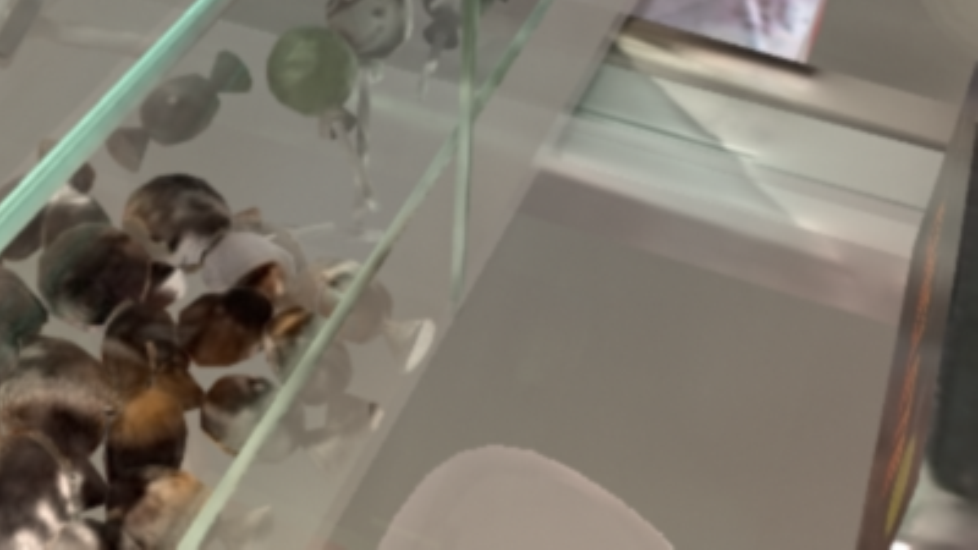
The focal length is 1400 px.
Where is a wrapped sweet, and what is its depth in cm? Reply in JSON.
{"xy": [106, 277], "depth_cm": 31.1}
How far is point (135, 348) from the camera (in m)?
0.300
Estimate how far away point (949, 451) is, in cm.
21.9
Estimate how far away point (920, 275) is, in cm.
30.8
